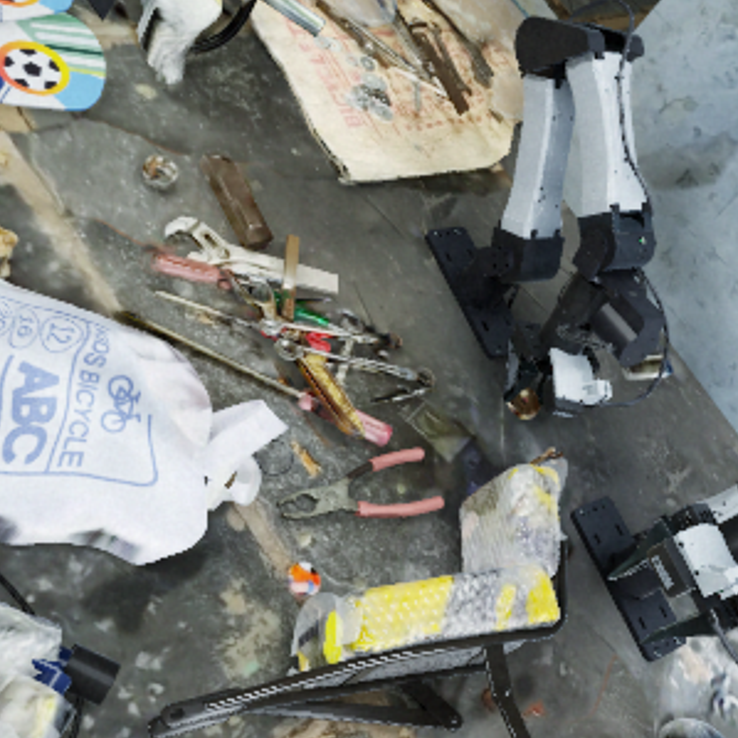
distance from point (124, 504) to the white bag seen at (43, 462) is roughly eight centimetres
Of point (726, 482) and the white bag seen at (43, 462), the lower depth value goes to the white bag seen at (43, 462).
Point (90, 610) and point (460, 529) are forty-three centimetres apart.
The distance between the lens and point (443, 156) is one hundred fifty-seven centimetres.
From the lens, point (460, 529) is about one hundred twenty-seven centimetres away.
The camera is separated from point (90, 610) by one hundred five centimetres.
